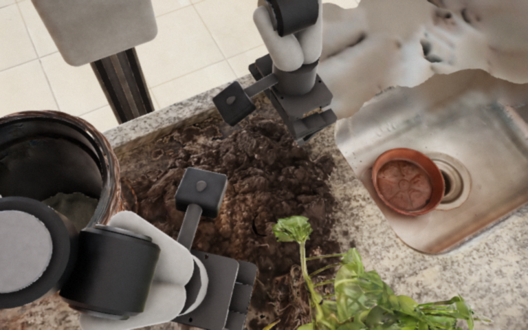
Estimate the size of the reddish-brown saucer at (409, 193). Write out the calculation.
True span ≈ 14.4 cm
Edge pixels: (372, 181), (444, 181)
Span in the image = 444 − 372 = 72 px
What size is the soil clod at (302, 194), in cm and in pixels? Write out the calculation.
True span ≈ 3.4 cm
Edge pixels: (295, 186), (310, 202)
Span in the image = √((310 − 295)² + (202 − 186)²) = 22 px
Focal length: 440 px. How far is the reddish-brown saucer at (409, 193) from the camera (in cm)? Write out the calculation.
Depth = focal length × true span ÷ span in the image = 440 × 14.4 ÷ 72 = 88.0 cm
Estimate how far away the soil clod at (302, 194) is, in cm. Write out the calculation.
Depth = focal length × true span ÷ span in the image = 440 × 3.4 ÷ 22 = 68.0 cm
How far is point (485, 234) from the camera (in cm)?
65.9
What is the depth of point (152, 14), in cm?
74.2
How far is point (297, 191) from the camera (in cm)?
64.8
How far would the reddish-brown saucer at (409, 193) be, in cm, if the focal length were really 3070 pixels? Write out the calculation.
Depth = focal length × true span ÷ span in the image = 3070 × 14.4 ÷ 72 = 614.0 cm
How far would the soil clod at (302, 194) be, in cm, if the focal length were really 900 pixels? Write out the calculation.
Depth = focal length × true span ÷ span in the image = 900 × 3.4 ÷ 22 = 139.1 cm
